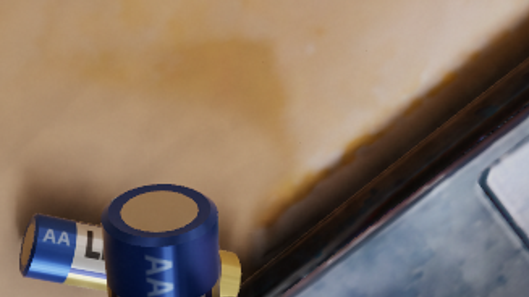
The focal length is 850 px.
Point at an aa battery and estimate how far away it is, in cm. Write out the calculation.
Location: (41, 250)
Endpoints: (61, 284), (72, 219)
Span in the image = sqrt((72 - 61)^2 + (284 - 219)^2) = 66 px
Physical span: about 1.4 cm
Distance = focal length * physical span / span in the image = 850 * 1.4 / 66 = 18.0 cm
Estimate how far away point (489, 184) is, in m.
0.198
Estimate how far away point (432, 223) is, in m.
0.200
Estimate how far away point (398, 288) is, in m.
0.207
